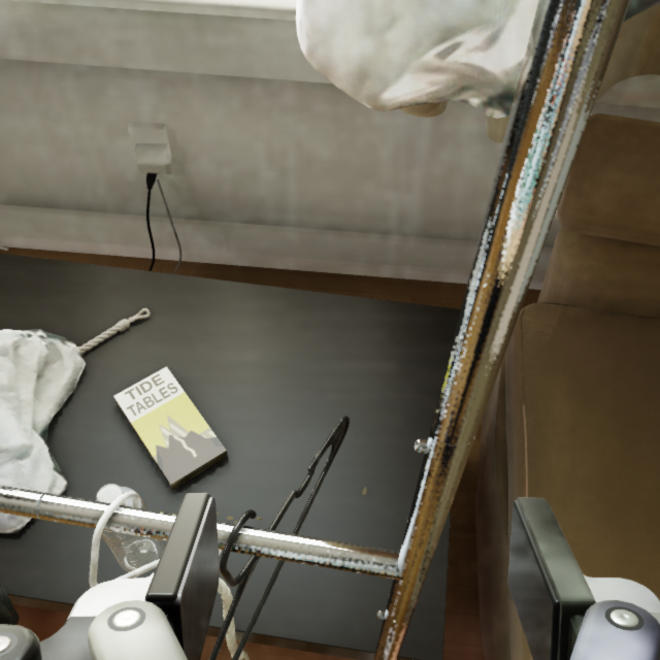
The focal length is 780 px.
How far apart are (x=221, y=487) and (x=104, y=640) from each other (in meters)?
1.002

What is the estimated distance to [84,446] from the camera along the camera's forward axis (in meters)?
1.133

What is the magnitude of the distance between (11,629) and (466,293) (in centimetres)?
24.6

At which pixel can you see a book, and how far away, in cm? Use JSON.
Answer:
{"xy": [176, 435], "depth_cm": 112.2}

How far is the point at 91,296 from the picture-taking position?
1.291 m

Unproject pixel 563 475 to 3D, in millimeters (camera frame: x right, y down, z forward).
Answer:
(337, 210, 1118)

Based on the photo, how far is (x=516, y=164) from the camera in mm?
263

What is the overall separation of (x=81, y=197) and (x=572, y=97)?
1692 mm

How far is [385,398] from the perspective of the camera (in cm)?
118.3

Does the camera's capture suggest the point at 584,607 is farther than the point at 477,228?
No

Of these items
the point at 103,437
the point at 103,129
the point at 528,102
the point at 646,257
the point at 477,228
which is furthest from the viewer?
the point at 477,228

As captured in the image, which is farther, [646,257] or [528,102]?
[646,257]

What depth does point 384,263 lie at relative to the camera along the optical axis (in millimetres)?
1862

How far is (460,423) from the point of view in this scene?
0.402 meters

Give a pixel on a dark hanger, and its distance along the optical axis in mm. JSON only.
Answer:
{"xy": [338, 433], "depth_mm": 872}

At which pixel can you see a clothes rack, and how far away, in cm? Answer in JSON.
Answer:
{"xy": [493, 290], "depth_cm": 31.4}

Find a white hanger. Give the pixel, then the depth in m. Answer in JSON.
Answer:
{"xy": [94, 547], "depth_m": 0.630}

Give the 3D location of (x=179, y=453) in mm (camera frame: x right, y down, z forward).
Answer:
(-214, 176, 1106)

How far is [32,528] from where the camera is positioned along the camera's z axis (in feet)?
3.478

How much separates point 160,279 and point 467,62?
1.075 meters

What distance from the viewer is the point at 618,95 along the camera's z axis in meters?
1.309
